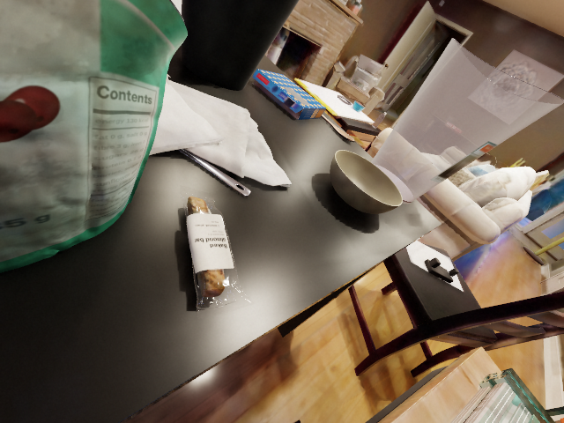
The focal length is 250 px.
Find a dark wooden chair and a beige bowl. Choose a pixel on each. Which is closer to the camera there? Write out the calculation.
Dark wooden chair: at (430, 305), depth ≈ 93.9 cm
Beige bowl: at (347, 173), depth ≈ 56.3 cm
Compare the depths: 56.3 < 93.9
Closer: beige bowl
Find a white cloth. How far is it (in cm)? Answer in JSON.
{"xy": [228, 120], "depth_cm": 46.3}
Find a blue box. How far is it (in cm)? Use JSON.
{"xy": [293, 103], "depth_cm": 69.4}
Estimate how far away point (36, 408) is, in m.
0.146
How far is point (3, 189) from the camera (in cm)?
13.5
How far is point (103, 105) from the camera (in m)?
0.150
